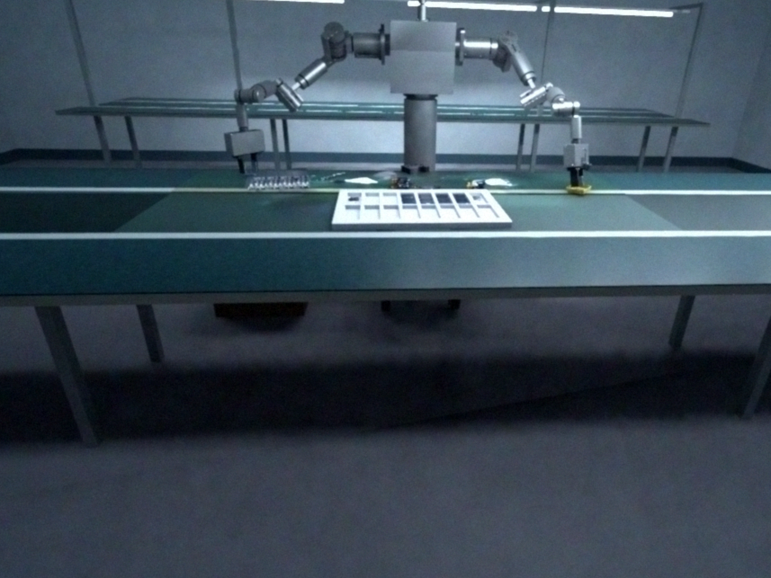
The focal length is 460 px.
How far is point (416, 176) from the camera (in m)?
1.948
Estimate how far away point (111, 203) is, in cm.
152.9
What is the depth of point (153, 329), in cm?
187.2
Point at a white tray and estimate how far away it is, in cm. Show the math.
Location: (452, 216)
Edge pixels: (335, 209), (502, 209)
Span in pixels = 502 - 335 = 167 px
Physical span ≈ 54.2 cm
Depth = focal length · physical span / span in pixels = 460 · 54.2 / 167 = 149.3 cm
